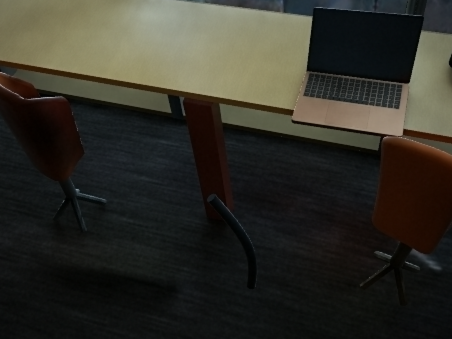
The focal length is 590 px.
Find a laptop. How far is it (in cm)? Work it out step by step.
Pixel: (336, 80)
Endpoints: (346, 130), (368, 11)
Size in the image = √((368 - 346)² + (130 - 11)²) = 121 px
True size ≈ 37.4 cm
Depth = focal length · true size / size in the image = 590 · 37.4 / 121 = 182.4 cm
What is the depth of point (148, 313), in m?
2.249
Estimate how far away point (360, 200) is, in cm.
247.7
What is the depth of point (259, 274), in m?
2.308
